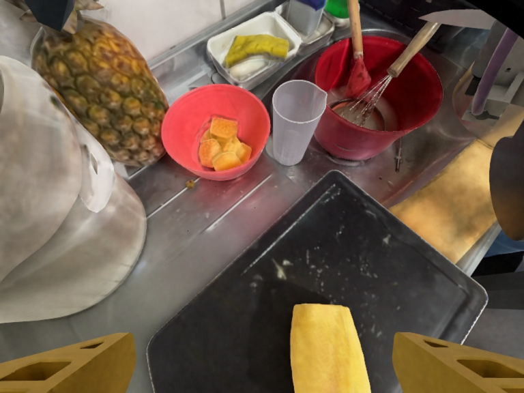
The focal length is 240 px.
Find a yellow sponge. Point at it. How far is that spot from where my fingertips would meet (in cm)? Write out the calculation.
Where the fingertips would meet: at (264, 342), depth ≈ 8.6 cm
Yellow sponge: at (242, 48), depth ≈ 41.5 cm
Ahead = object depth - fingertip depth = 41.5 - 8.6 = 32.9 cm
Right of the fingertips ≈ -3.5 cm
Down from the fingertips ≈ -30.9 cm
Total distance = √(ahead² + right² + down²) = √(32.9² + (-3.5)² + (-30.9)²) = 45.3 cm
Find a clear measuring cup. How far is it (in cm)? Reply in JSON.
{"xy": [308, 100], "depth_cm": 42.2}
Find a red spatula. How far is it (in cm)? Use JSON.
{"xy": [355, 87], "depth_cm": 49.2}
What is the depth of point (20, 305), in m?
0.201
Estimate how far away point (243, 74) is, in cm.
41.3
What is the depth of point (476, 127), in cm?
37.9
